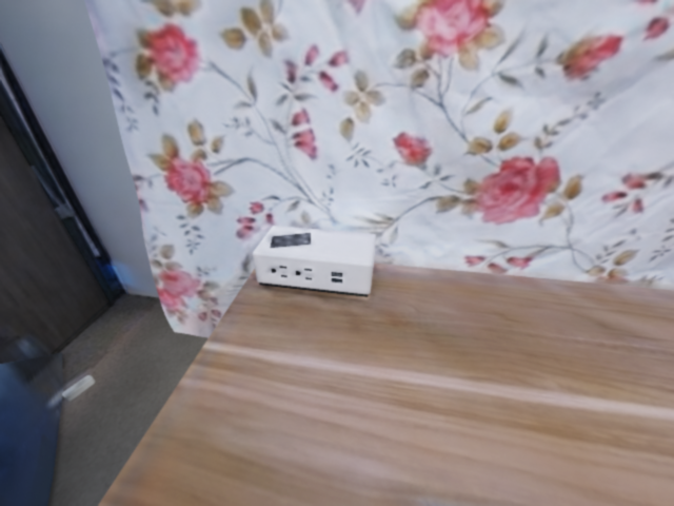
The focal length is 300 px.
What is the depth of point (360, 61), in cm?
31.4
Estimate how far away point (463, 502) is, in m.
0.193
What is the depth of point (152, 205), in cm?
38.6
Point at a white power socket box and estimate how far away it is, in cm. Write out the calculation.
Location: (317, 256)
Edge pixels: (252, 252), (373, 265)
Size in pixels = sqrt((373 - 252)^2 + (265 - 252)^2) = 122 px
Real size ≈ 13.9 cm
Distance = focal length * real size / size in pixels = 300 * 13.9 / 122 = 34.2 cm
